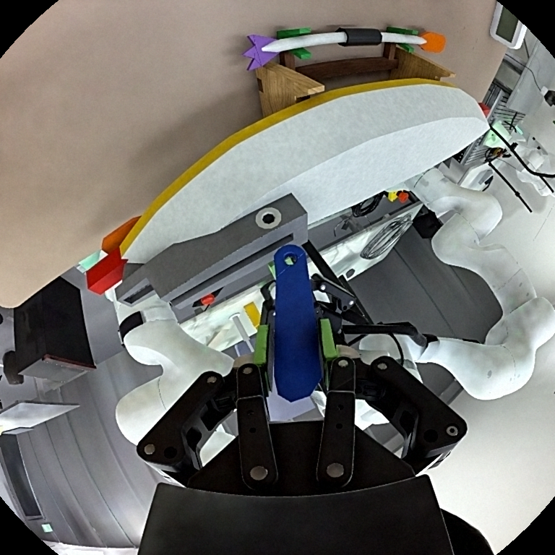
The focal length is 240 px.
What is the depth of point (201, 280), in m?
0.180
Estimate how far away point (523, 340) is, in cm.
31.3
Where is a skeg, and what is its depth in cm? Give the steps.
Location: (299, 307)
Edges: (274, 325), (315, 320)
Span in pixels = √((315 - 274)² + (325 - 320)²) = 41 px
Physical span ≈ 2.8 cm
Depth = focal length × physical span / span in pixels = 240 × 2.8 / 41 = 16.4 cm
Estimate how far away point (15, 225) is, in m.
0.159
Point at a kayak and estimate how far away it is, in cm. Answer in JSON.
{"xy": [360, 126], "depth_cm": 16.6}
